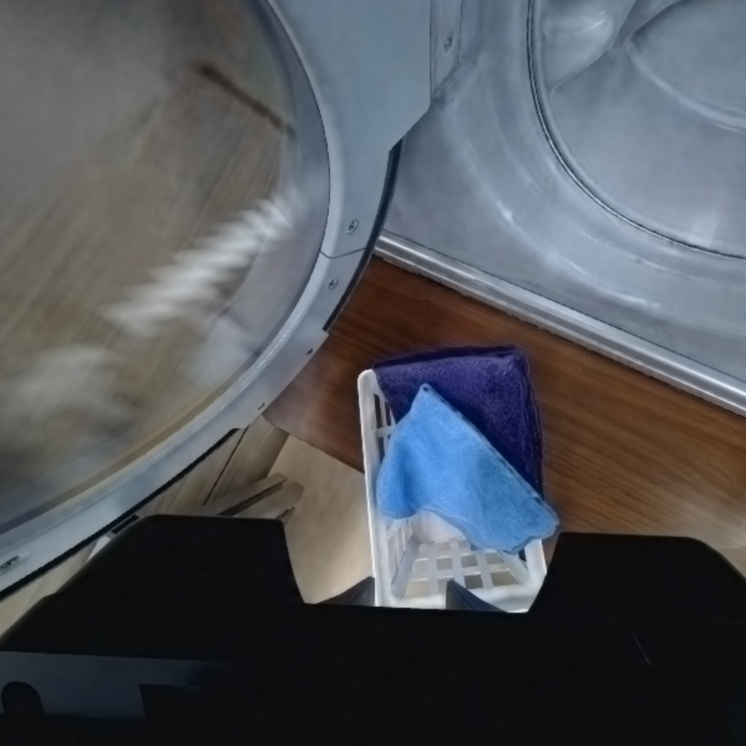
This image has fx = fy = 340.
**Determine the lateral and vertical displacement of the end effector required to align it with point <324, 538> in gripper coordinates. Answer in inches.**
left by 4.1 inches, down by 7.4 inches

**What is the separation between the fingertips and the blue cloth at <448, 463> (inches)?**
3.1 inches

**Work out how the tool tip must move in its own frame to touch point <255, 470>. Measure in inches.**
left by 6.7 inches, down by 3.9 inches, forward by 8.2 inches

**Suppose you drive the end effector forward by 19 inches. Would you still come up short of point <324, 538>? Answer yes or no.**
no

